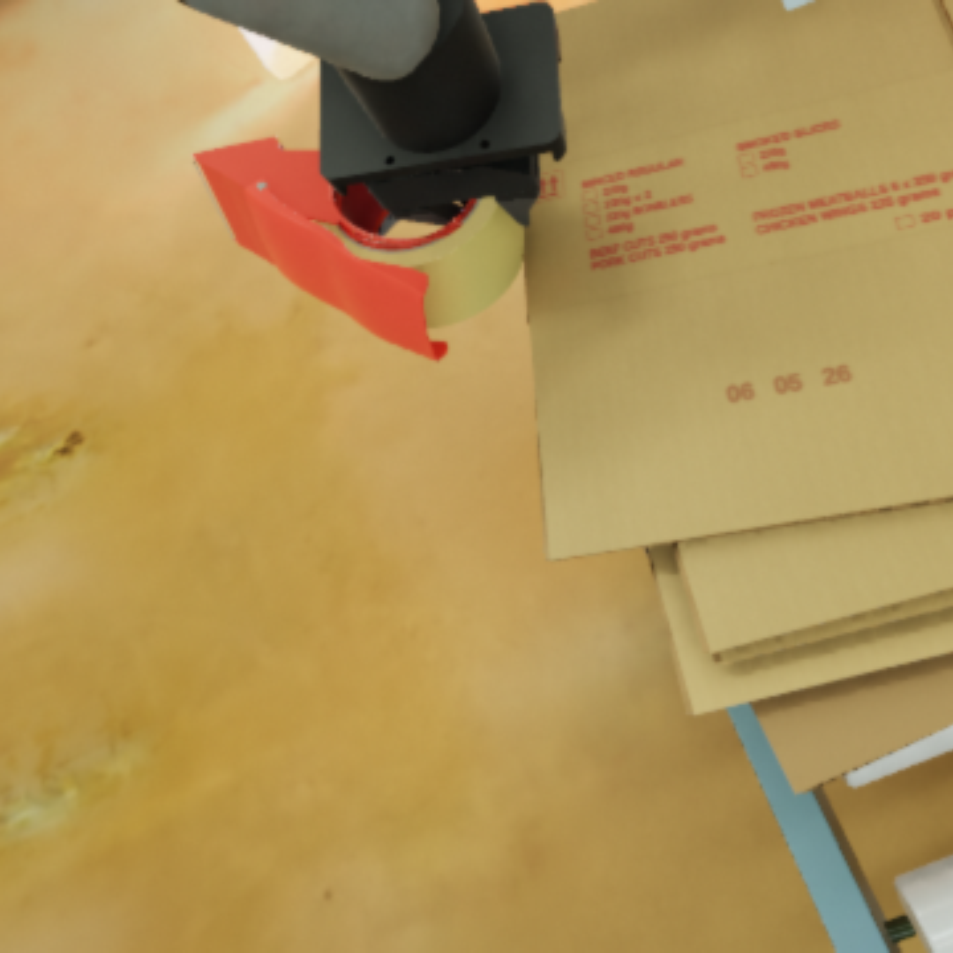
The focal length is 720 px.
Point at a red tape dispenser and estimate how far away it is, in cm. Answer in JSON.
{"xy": [435, 287], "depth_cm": 35.6}
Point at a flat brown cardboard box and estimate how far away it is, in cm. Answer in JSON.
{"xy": [832, 562], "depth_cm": 30.0}
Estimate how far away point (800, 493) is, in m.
0.308
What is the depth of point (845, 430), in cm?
31.4
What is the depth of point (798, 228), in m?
0.359
